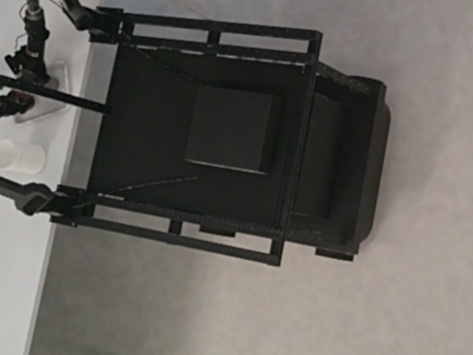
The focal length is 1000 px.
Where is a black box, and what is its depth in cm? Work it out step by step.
Pixel: (214, 129)
Opposite edges: (192, 121), (276, 136)
Apparent span = sqrt((276 - 192)^2 + (136 - 121)^2) = 85 px
True span ≈ 26.9 cm
Distance = focal length * true span / apparent span = 1000 * 26.9 / 85 = 316.5 cm
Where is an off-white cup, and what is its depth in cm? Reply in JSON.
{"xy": [25, 159], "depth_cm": 320.5}
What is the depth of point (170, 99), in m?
3.163
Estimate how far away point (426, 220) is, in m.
3.494
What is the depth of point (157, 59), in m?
3.217
